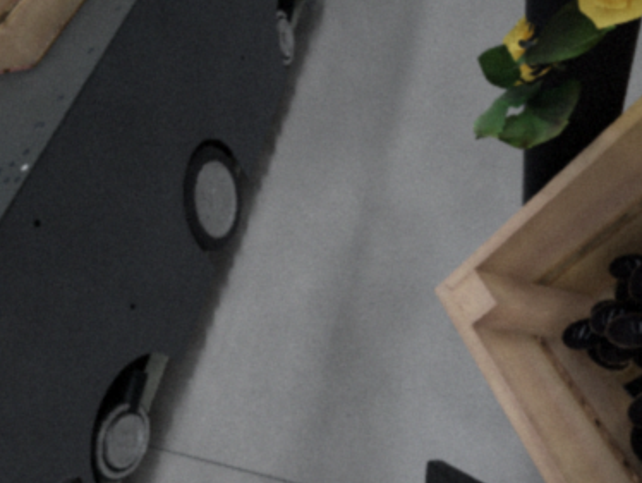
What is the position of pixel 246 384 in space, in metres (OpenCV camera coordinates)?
(-0.134, 0.252, 0.854)

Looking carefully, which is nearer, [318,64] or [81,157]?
[81,157]

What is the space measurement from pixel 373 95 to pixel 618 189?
970mm

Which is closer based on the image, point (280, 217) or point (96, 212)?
point (96, 212)

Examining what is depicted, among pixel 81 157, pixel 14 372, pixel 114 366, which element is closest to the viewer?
pixel 14 372

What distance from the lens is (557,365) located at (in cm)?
33.5

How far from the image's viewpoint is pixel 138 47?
766 millimetres

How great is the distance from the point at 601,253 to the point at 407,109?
861 mm

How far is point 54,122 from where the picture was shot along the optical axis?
2.049 feet

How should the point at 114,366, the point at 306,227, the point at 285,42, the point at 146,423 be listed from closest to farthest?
the point at 114,366, the point at 146,423, the point at 306,227, the point at 285,42

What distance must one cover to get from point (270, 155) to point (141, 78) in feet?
1.516

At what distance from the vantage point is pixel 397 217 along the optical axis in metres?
0.986

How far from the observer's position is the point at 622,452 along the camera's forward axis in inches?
11.72

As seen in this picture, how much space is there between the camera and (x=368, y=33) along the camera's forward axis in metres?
1.371

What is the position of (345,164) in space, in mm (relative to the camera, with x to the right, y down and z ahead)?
(45, -161, 1112)

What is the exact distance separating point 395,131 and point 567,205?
85.8 cm

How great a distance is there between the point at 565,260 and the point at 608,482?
0.427 feet

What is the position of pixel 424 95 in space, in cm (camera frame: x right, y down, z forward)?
(21.2, -30.8, 116.6)

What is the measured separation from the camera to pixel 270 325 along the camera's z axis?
36.04 inches

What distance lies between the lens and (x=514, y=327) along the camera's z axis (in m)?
0.324

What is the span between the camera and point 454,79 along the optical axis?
1.168 metres

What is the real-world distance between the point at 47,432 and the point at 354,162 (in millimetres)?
785

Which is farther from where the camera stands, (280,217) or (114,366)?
(280,217)
